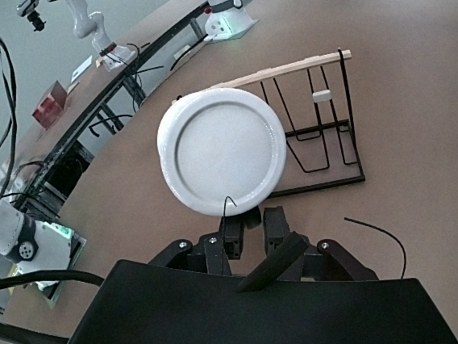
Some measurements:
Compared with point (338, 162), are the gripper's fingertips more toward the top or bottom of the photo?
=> bottom
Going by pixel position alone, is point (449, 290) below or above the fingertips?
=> below
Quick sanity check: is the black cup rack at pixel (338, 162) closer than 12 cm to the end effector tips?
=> no
